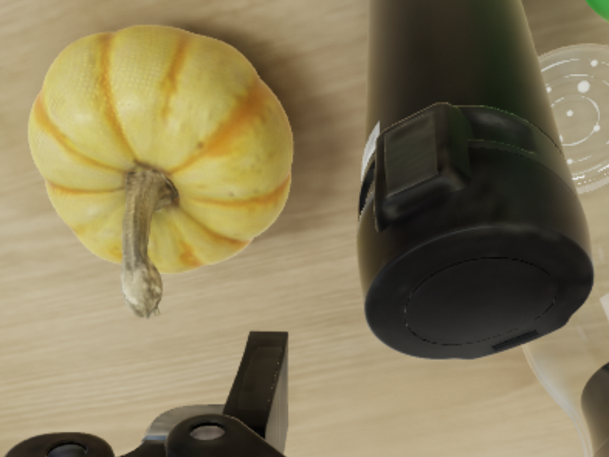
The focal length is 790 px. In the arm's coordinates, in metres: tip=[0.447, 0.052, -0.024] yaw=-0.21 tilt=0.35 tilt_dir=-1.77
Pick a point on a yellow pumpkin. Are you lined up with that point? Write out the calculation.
Yellow pumpkin: pixel (202, 152)
Going straight down, the gripper lands at: (484, 260)
Error right in the picture ≈ -0.105 m
Error up in the picture ≈ -0.070 m, after correcting for the viewing angle (in raw pixels, the point is above the landing spot)
Picture right, in the arm's axes = (cos(yaw), sin(yaw)) = (cos(-0.21), sin(-0.21)) = (0.978, -0.208)
Picture up, in the arm's axes = (-sin(yaw), cos(yaw)) = (0.208, 0.978)
Move = error right * picture right + error up * picture up = -0.105 * (0.978, -0.208) + (-0.070) * (0.208, 0.978) = (-0.117, -0.047) m
Target = tip + move = (0.447, 0.052) + (-0.117, -0.047) = (0.330, 0.005) m
Distance to move = sqrt((-0.117)^2 + (-0.047)^2) = 0.126 m
Lined up (within 0.02 m)? 0.126 >= 0.02, so no
